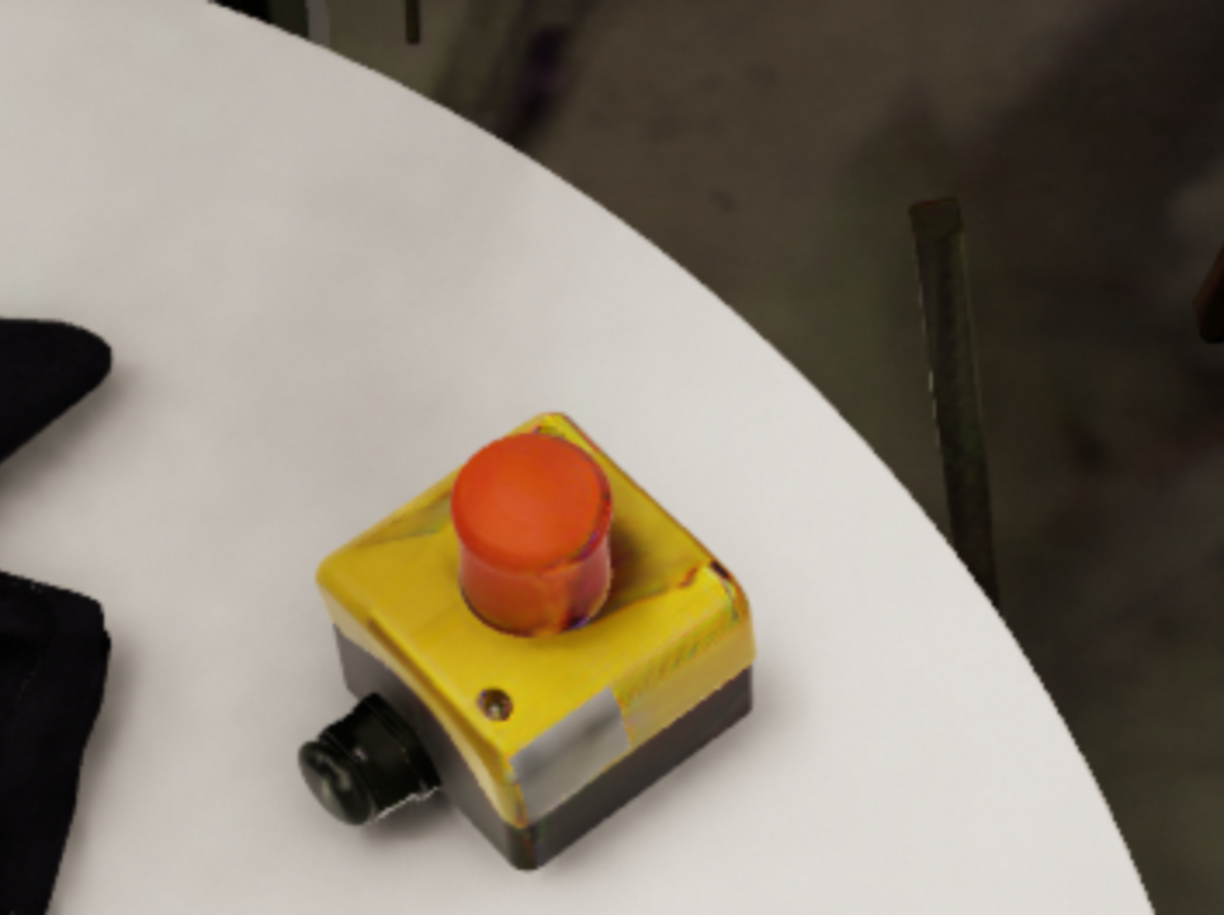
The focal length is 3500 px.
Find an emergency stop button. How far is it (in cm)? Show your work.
Location: (525, 559)
Endpoints: (316, 799), (683, 527)
Apparent size = sqrt((683 - 316)^2 + (799 - 527)^2) = 457 px
True size ≈ 11.1 cm
Distance from the camera = focal length * true size / apparent size = 3500 * 11.1 / 457 = 85.0 cm
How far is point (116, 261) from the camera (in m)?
0.957
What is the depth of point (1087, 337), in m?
1.842
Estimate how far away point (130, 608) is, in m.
0.899
